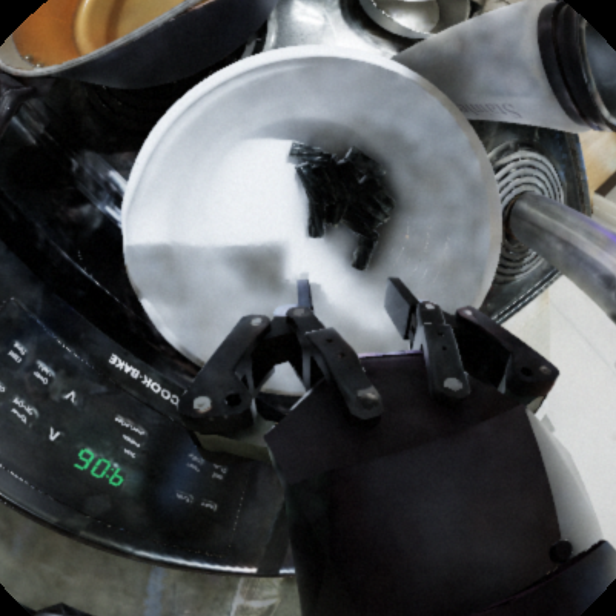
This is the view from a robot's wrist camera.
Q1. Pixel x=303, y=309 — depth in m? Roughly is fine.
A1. Depth: 0.12 metres.

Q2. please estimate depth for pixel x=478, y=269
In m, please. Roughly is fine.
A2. It's roughly 0.20 metres from the lens.

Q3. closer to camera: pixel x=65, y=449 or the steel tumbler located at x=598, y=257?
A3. Pixel x=65, y=449 is closer.

